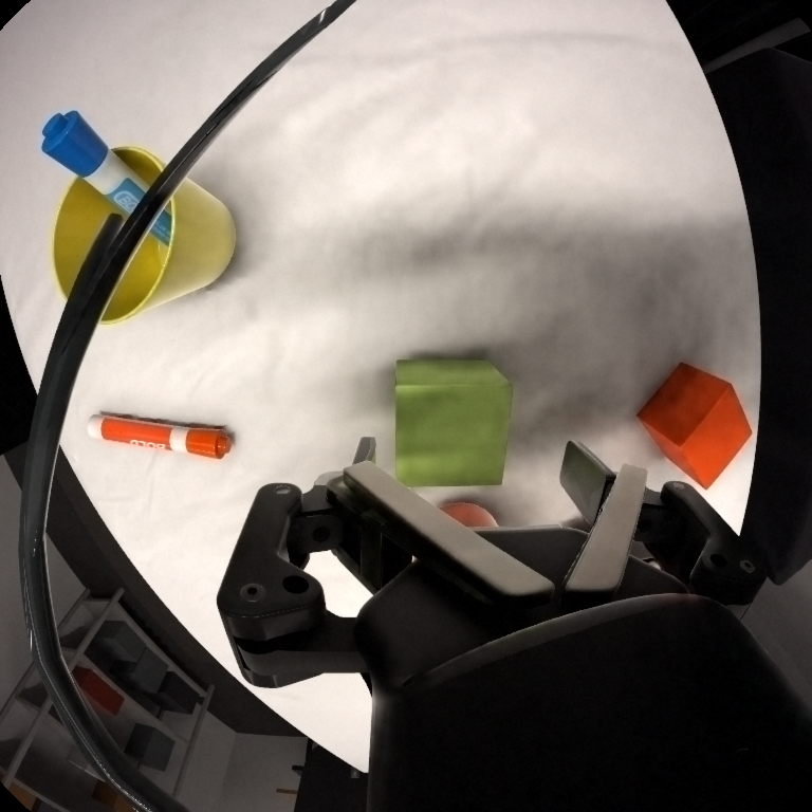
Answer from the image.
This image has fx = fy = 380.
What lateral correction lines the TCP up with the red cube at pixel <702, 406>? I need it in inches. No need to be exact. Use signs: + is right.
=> 6
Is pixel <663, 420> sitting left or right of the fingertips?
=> right
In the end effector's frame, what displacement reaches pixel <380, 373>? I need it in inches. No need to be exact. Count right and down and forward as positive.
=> (-2, -1, 2)
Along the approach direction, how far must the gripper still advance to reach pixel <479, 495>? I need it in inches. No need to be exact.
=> 2
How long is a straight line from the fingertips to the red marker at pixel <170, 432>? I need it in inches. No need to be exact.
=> 7
